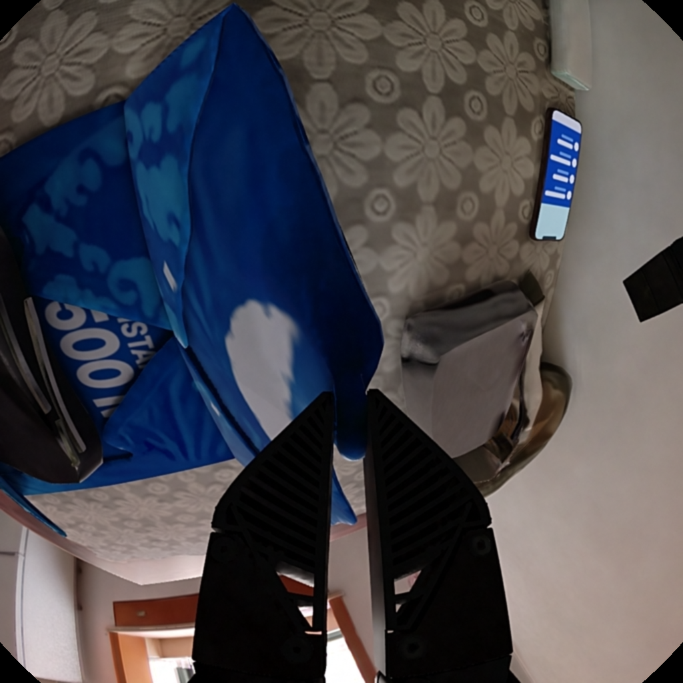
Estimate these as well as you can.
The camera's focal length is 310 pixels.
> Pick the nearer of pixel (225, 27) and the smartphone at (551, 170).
Pixel (225, 27)
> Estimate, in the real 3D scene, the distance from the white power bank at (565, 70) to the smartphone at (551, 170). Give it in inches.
4.9 in
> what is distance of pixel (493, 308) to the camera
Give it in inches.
11.8 in
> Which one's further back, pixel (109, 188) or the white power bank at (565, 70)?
The white power bank at (565, 70)
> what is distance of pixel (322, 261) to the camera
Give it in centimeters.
8.5 cm
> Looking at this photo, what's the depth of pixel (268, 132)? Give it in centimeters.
7.7 cm
